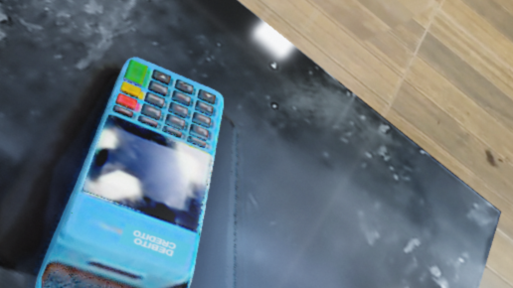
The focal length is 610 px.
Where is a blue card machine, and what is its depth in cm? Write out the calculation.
Position in the image: (130, 271)
Opposite edges: (79, 174), (202, 224)
Span in pixels = √((202 - 79)² + (224 - 174)²) = 133 px
Real span ≈ 7.2 cm
Distance from the camera = focal length · real span / span in pixels = 610 · 7.2 / 133 = 33.0 cm
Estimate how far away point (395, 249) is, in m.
0.459
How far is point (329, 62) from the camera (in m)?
1.777
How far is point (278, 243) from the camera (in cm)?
42.0
